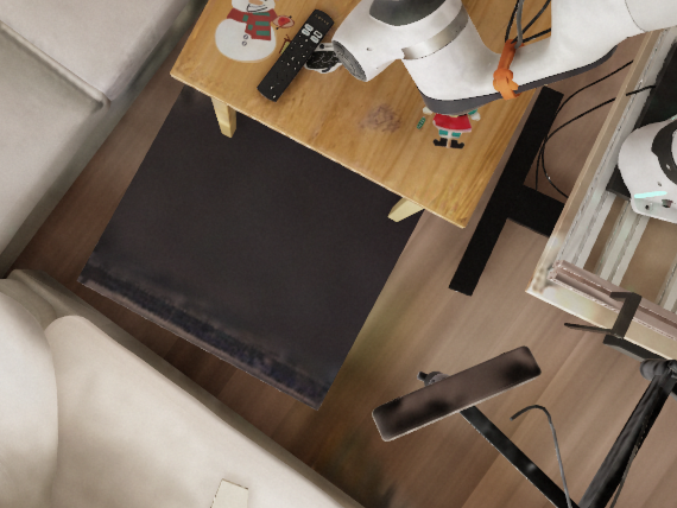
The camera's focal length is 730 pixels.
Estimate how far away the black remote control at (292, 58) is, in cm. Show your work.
Real size ≈ 15.7 cm
Endpoints: (264, 97), (326, 13)
Size in the image = √((326 − 264)² + (97 − 13)²) = 104 px
Distance from the camera = focal length × real size / size in the image = 730 × 15.7 / 104 = 110.2 cm
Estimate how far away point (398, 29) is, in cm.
86.5
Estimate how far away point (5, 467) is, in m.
1.422
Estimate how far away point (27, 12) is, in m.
1.620
